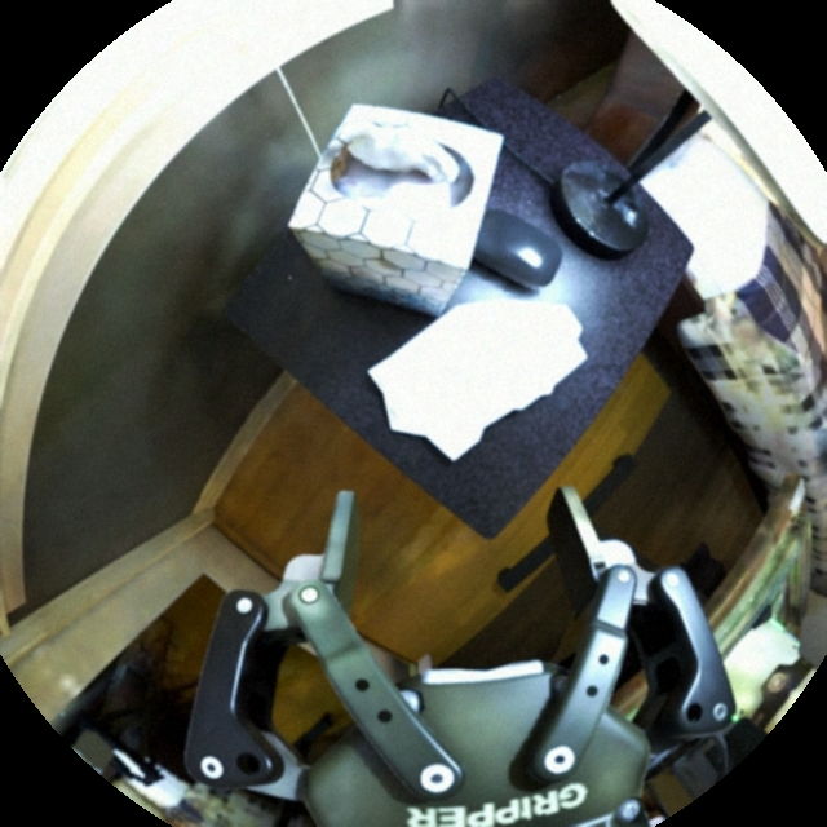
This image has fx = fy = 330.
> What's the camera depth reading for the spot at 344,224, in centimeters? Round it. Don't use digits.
sixteen centimetres
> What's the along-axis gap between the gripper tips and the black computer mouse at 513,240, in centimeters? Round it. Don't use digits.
twenty-one centimetres
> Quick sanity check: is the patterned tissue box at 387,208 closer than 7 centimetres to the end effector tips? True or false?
false
